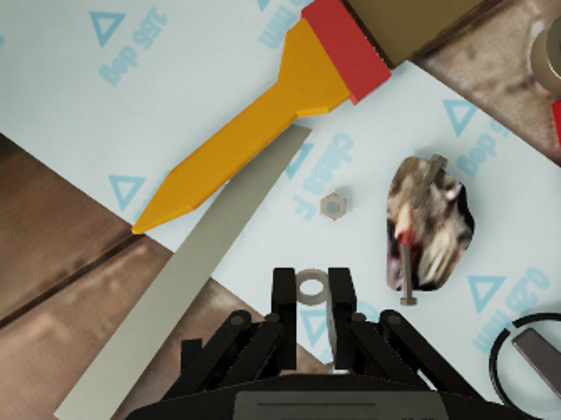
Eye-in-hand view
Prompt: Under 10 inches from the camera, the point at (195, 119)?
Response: Yes

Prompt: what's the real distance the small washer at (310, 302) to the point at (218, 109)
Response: Roughly 4.4 inches in a straight line.

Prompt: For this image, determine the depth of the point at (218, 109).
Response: Estimated at 8.7 inches.

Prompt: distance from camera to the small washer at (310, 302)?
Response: Its depth is about 6.0 inches.

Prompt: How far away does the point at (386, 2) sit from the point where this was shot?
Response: It's 8.4 inches away.

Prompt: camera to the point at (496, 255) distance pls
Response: About 8.4 inches.

